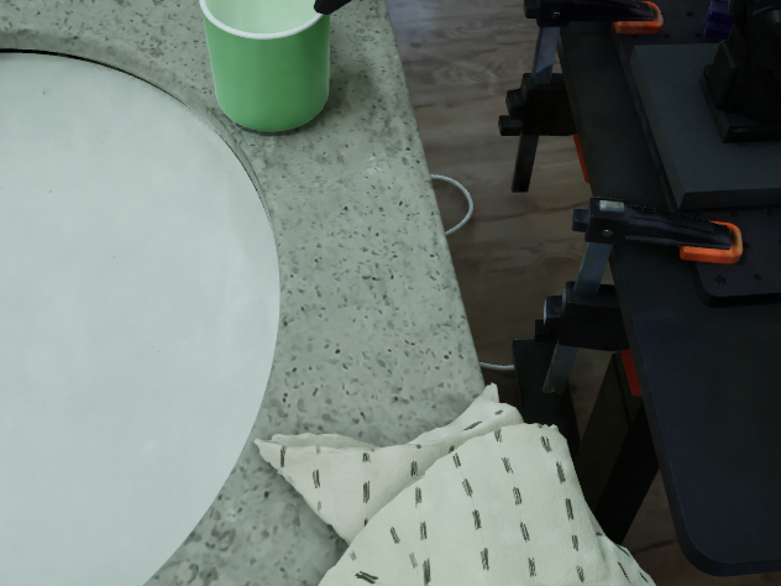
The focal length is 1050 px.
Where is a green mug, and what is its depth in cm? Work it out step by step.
Location: (267, 20)
Edge pixels: (209, 50), (329, 34)
Span in pixels = √((329 − 209)² + (50 − 34)²) = 121 px
Actual span ≈ 7.1 cm
Distance = focal length × actual span / span in pixels = 1050 × 7.1 / 121 = 61.6 cm
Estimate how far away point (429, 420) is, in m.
0.544
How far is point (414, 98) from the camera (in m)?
1.894
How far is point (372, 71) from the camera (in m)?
0.709
